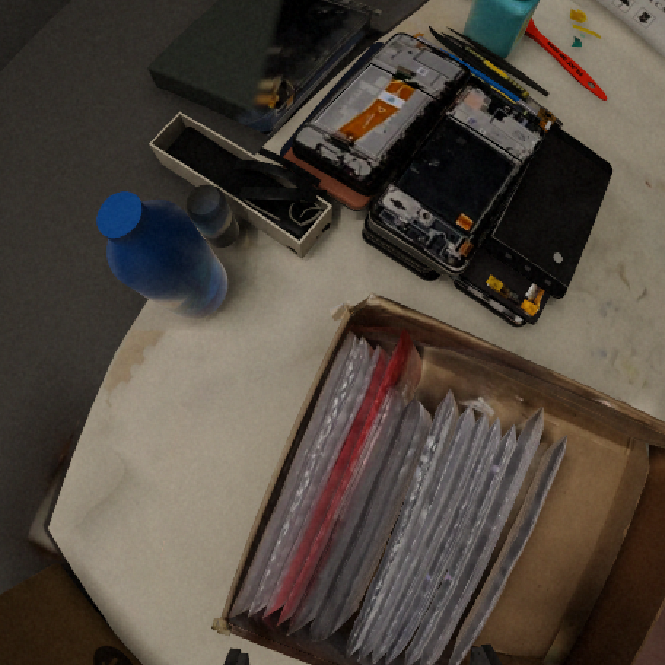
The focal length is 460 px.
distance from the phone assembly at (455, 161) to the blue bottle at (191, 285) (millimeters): 204
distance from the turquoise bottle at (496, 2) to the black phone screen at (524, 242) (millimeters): 225
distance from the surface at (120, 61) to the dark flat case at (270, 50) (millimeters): 168
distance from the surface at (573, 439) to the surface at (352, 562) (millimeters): 202
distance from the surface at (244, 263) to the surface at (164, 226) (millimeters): 122
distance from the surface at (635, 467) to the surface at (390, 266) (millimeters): 265
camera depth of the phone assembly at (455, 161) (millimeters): 309
